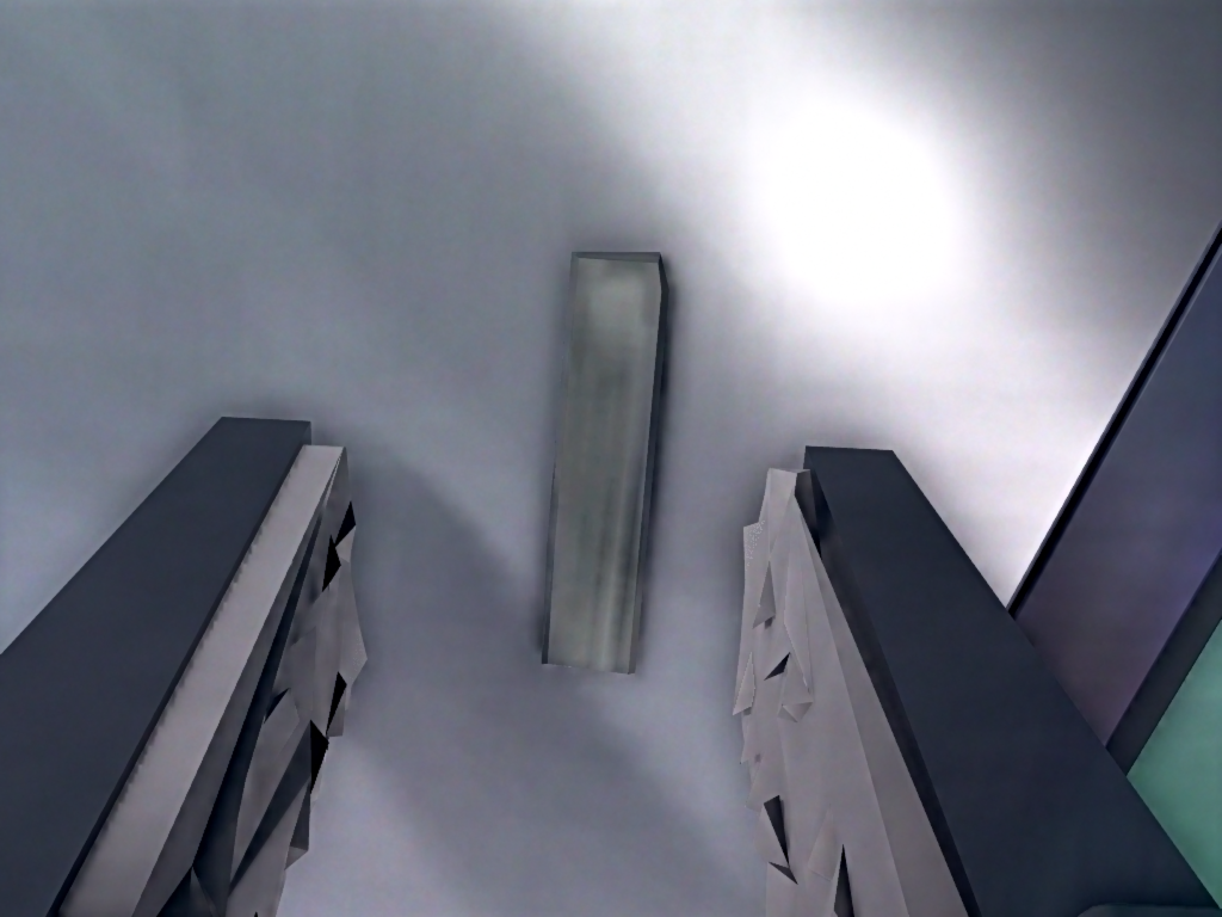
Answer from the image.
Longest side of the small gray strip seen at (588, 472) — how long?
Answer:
My estimate is 0.025 meters.
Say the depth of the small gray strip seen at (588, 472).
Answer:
Estimated at 0.078 meters.
